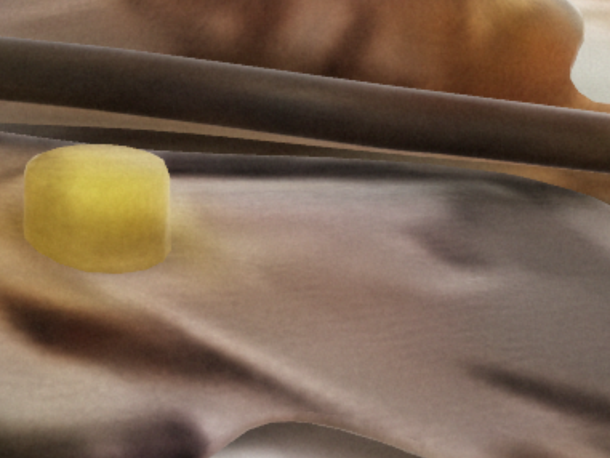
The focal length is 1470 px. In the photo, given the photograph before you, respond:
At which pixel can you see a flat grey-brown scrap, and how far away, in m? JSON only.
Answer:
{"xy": [362, 300], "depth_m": 0.221}

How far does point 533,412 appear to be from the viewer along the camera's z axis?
0.630ft

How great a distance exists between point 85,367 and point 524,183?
4.38 inches

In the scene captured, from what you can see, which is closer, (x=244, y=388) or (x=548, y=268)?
(x=244, y=388)

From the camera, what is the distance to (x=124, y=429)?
0.186 m

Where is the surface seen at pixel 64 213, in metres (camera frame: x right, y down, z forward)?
(-0.036, -0.002, 0.219)

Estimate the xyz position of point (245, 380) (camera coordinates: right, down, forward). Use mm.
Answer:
(-8, 21, 201)

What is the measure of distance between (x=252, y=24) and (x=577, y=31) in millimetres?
69

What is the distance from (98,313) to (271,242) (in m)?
0.039

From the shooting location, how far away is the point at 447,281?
0.750ft

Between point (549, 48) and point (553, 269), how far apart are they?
0.065 metres

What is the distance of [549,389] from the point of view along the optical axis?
19.7 centimetres

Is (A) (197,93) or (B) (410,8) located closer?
(A) (197,93)

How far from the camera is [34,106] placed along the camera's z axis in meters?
0.329

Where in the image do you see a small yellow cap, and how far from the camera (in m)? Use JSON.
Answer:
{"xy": [119, 184], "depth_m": 0.218}

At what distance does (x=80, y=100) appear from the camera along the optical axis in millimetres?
246

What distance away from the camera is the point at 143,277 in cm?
22.2

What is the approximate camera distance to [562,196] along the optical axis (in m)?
0.272

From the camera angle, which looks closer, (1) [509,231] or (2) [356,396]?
(2) [356,396]
